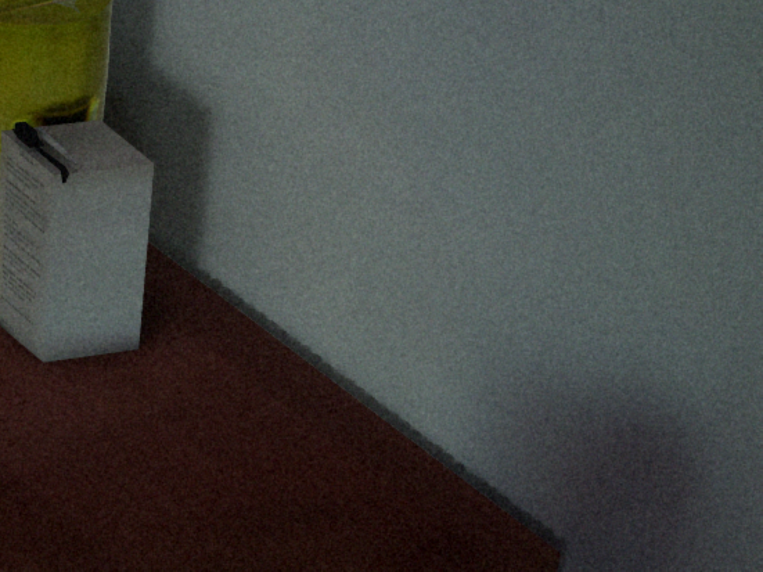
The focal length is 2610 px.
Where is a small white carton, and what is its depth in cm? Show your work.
Position in the image: (78, 309)
Edge pixels: (68, 358), (78, 122)
Size in pixels = √((78 - 68)² + (358 - 122)²) = 236 px
Real size ≈ 15.8 cm
Distance = focal length × real size / size in pixels = 2610 × 15.8 / 236 = 174.7 cm
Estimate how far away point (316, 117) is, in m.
1.65
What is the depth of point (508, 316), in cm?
156.3
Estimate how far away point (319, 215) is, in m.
1.68
